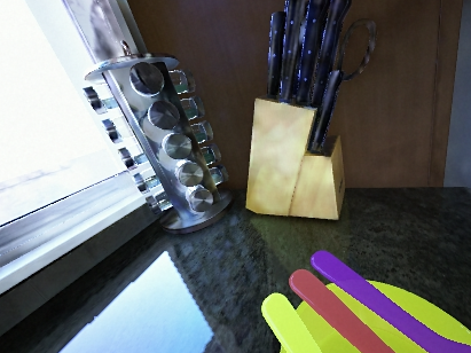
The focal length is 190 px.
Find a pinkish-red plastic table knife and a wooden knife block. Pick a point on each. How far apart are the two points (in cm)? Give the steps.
Pinkish-red plastic table knife: pixel (309, 292), depth ≈ 15.0 cm
Wooden knife block: pixel (282, 149), depth ≈ 29.8 cm
Gap in the image plane ≈ 13.1 cm
Depth gap = 29.8 - 15.0 = 14.8 cm
Distance = √(gap in the image plane² + depth gap²) = √(13.1² + 14.8²) = 19.8 cm
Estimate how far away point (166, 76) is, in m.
0.35
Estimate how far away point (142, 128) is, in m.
0.34
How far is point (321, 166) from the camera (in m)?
0.28
